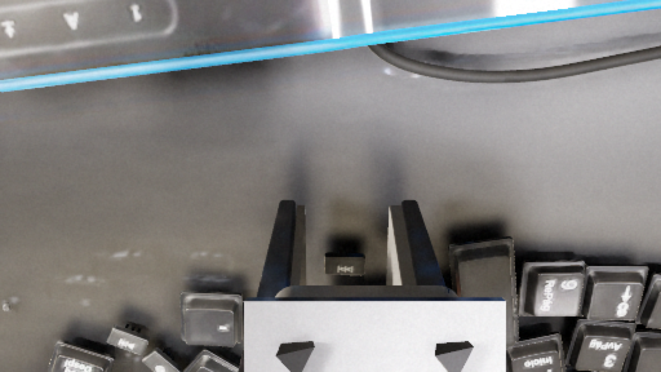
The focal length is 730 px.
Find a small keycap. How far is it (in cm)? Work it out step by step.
Pixel: (332, 266)
Opposite edges: (324, 262), (365, 262)
Size in pixels = 365 - 324 = 41 px
True size ≈ 1.1 cm
Depth = focal length × true size / size in pixels = 730 × 1.1 / 41 = 19.6 cm
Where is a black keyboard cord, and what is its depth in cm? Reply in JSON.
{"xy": [382, 48], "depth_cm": 16.9}
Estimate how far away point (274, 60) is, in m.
0.185
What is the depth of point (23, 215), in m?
0.205
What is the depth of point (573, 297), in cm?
20.7
